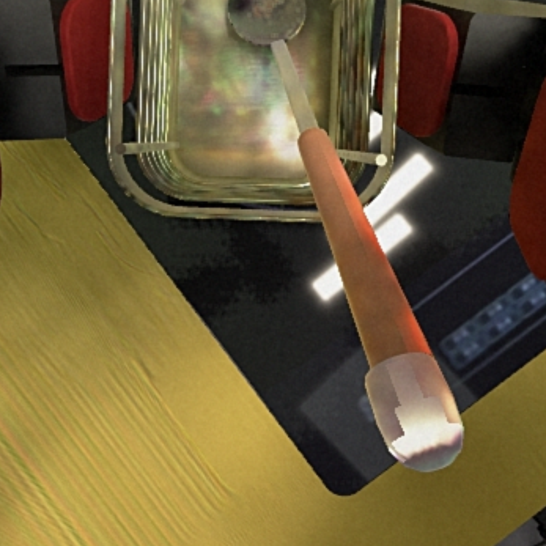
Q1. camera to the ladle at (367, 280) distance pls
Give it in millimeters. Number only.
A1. 106

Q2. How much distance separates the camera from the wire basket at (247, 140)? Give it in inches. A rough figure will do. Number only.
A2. 8

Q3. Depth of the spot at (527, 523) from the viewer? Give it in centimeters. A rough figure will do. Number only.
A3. 75

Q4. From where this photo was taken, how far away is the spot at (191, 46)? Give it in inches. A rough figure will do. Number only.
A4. 8

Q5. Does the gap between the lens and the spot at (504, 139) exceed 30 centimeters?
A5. No.

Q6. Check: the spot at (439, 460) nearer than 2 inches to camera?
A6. No.

